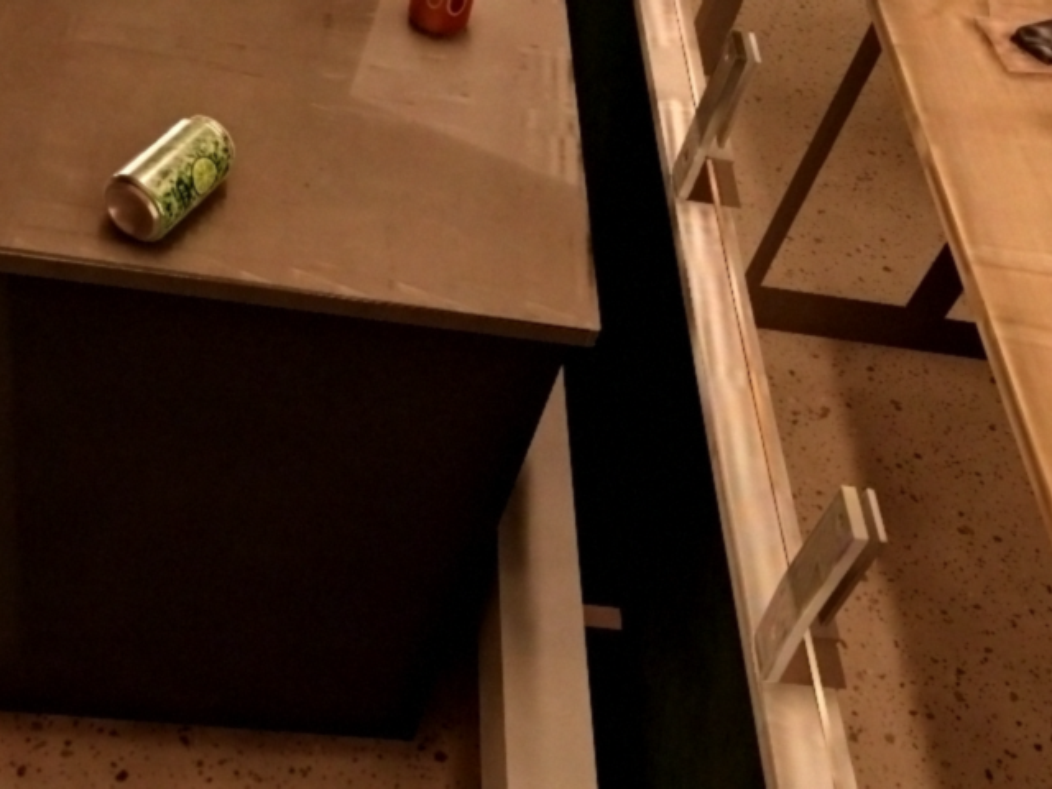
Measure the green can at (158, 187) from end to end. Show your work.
Physical span ≈ 12.8 cm
Edge pixels: (115, 224), (225, 131)
Apparent span = sqrt((225 - 115)^2 + (224 - 131)^2) = 144 px
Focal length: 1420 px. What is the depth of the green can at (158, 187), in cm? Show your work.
Distance = focal length * physical span / apparent span = 1420 * 12.8 / 144 = 126.2 cm
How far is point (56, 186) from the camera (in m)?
1.243
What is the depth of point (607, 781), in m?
1.604
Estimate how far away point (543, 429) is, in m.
1.768
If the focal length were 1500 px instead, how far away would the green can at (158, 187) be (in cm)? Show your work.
Distance = focal length * physical span / apparent span = 1500 * 12.8 / 144 = 133.3 cm
